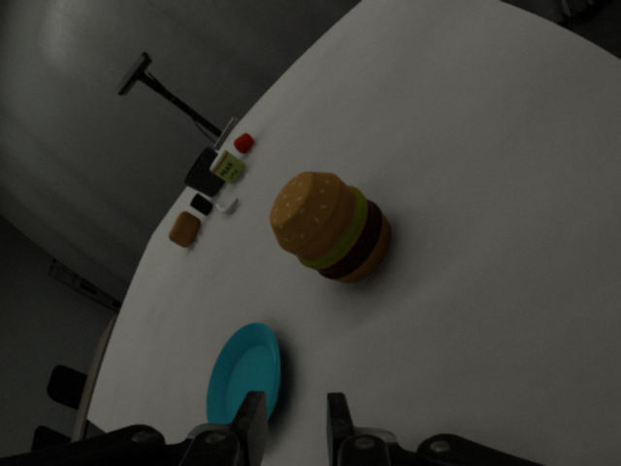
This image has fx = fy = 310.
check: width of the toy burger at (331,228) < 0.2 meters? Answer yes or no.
Yes.
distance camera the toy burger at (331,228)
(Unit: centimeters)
~15.2 centimeters.
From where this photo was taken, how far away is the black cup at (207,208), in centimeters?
~57.5 centimeters.
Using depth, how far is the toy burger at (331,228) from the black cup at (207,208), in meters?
~0.473 meters.
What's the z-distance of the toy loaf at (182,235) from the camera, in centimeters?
~54.7 centimeters.
